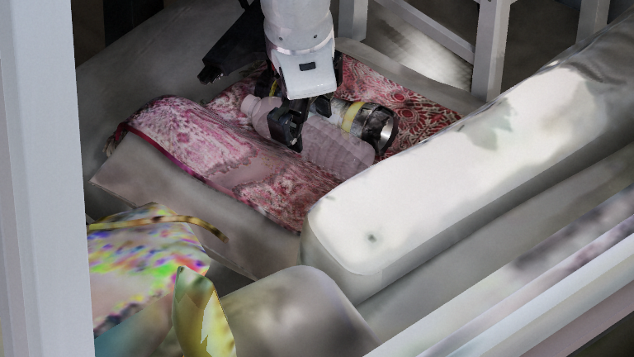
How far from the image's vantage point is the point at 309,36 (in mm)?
3054

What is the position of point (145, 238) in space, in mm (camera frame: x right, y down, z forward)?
(-190, 67, 2708)

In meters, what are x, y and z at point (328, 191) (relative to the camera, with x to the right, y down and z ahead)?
(0.015, 0.017, 3.178)

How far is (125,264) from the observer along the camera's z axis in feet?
8.736

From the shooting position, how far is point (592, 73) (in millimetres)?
3006

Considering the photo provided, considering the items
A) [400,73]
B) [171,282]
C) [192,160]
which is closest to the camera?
[171,282]

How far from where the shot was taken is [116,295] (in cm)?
260.7

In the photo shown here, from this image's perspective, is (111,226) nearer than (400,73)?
Yes

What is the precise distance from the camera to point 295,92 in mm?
3062

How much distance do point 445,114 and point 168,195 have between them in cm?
41.5

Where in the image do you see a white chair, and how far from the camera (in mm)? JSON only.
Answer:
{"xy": [494, 45], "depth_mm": 3305}

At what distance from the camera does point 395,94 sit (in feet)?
10.979

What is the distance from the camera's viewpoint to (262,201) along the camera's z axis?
3.125 metres

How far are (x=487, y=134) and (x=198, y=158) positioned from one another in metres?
0.437

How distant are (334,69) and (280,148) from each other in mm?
132

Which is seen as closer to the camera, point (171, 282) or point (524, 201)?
point (171, 282)

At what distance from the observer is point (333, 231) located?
275.7cm

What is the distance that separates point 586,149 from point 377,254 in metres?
0.363
